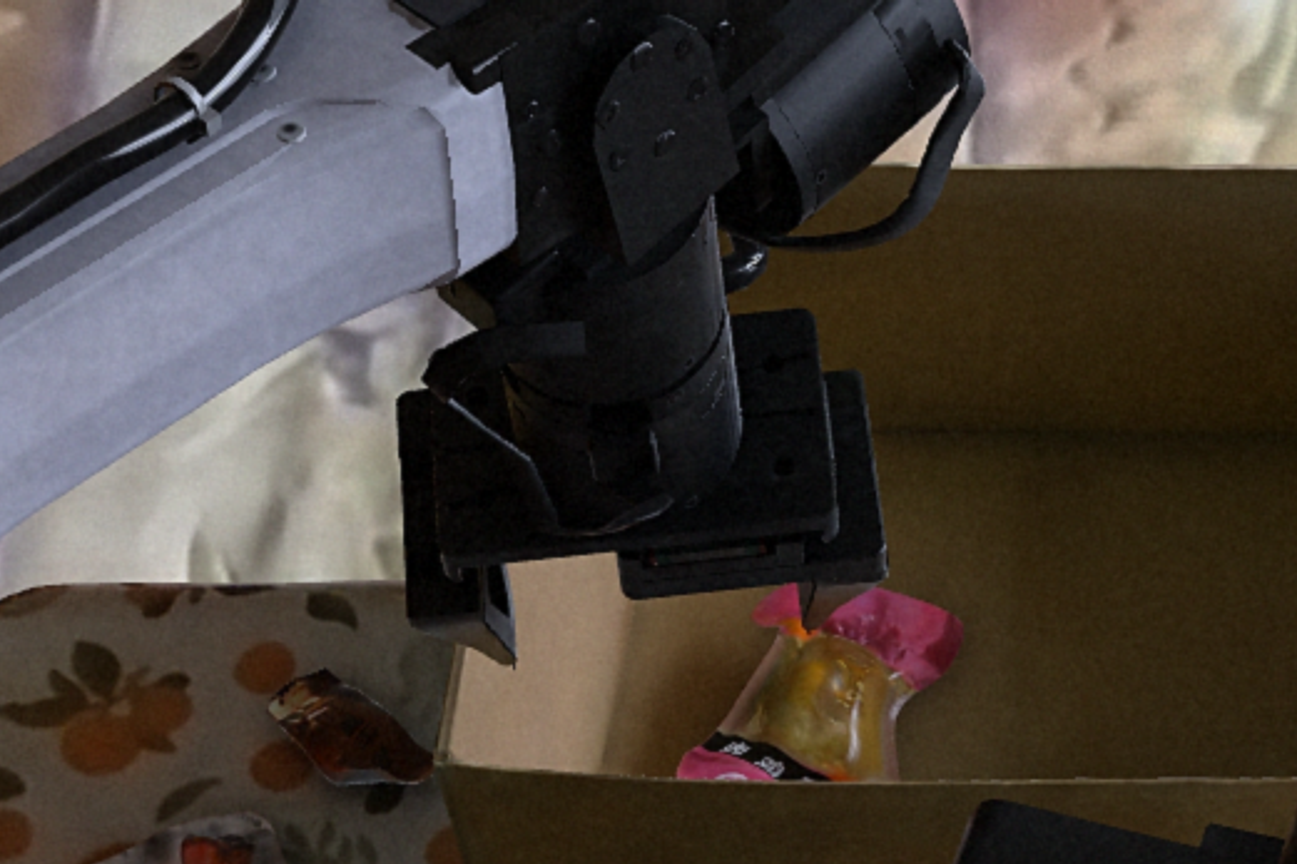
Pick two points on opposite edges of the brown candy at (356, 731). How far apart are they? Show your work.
True size ≈ 2.9 cm
Endpoints: (318, 770), (381, 707)
Size in pixels = √((381 - 318)² + (770 - 707)²) = 89 px
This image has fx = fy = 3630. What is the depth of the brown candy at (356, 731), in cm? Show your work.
Depth = focal length × true size / size in pixels = 3630 × 2.9 / 89 = 118.3 cm
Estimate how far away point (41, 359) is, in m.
0.70
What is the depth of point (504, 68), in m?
0.74
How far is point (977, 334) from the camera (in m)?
1.21
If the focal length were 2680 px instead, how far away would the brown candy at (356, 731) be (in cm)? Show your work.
Depth = focal length × true size / size in pixels = 2680 × 2.9 / 89 = 87.3 cm
